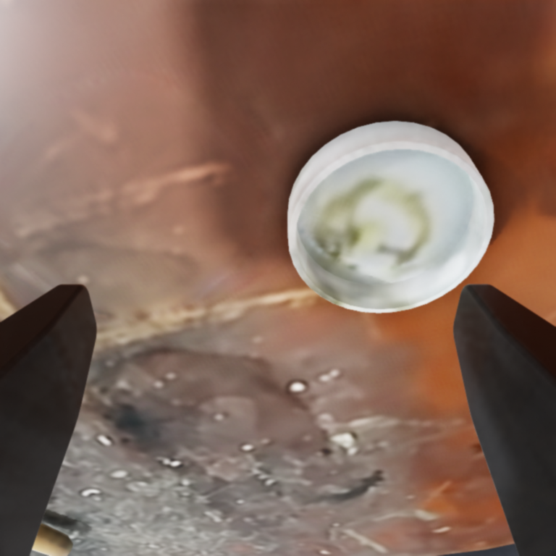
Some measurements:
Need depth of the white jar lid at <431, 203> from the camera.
11.1 centimetres
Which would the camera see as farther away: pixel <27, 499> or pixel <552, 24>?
pixel <552, 24>
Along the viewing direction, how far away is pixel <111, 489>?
18.3 centimetres
